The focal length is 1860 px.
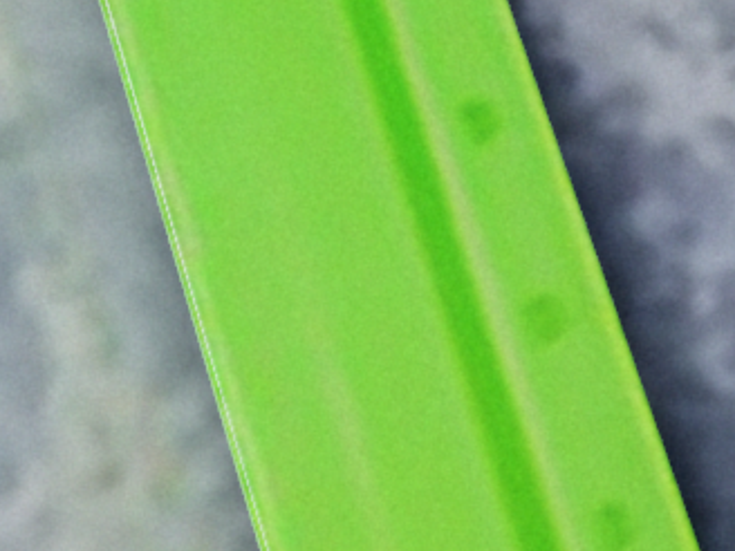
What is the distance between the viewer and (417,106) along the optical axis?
223 millimetres

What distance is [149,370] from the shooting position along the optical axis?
23.1cm

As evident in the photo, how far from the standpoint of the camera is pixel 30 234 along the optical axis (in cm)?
23.6

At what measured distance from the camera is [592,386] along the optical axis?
21.4 cm

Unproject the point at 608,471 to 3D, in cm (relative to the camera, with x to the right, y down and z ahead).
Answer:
(2.8, 2.2, 21.1)

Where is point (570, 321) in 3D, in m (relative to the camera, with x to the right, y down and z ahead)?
(0.024, 0.005, 0.216)

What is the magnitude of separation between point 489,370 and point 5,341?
61 mm

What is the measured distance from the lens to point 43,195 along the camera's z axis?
238 millimetres

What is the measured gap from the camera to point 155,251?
0.24 meters

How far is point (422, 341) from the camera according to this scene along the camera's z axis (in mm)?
215

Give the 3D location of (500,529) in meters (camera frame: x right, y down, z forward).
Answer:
(0.015, 0.029, 0.208)

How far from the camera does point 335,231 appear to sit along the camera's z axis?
0.716 feet

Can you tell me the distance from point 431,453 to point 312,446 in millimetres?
13

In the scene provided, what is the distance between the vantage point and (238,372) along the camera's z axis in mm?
213

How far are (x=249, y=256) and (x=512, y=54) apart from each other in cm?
4.1

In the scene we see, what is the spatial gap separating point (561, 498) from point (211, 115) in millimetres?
61

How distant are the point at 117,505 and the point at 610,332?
63 millimetres

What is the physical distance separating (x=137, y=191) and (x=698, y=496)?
0.264 feet
